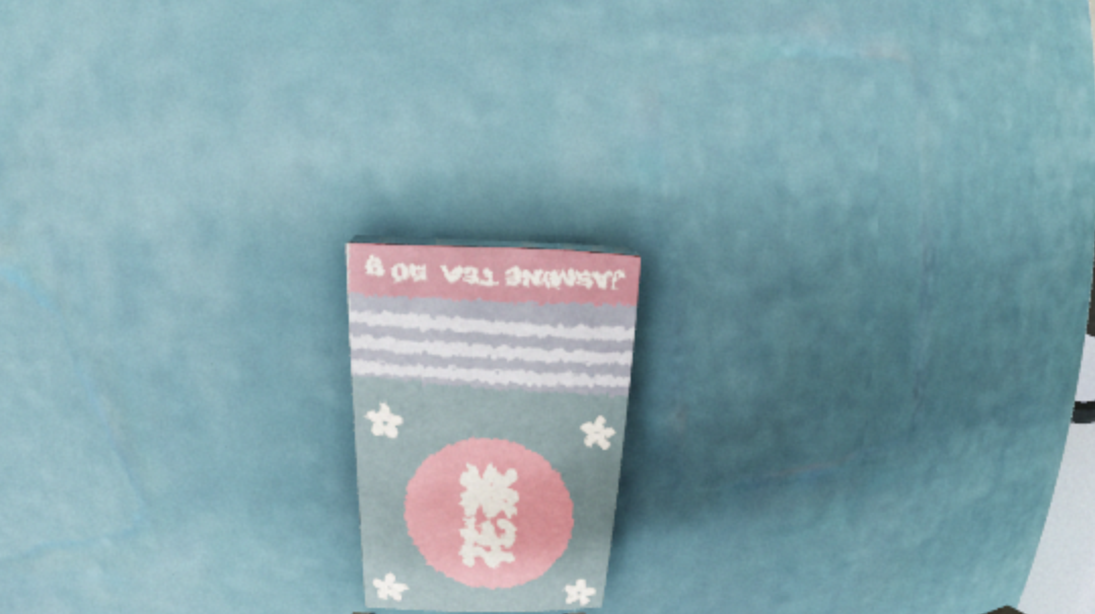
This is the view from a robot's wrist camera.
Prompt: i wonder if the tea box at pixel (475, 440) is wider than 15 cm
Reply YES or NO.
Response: NO.

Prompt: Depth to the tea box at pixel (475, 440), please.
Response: 22.6 cm.

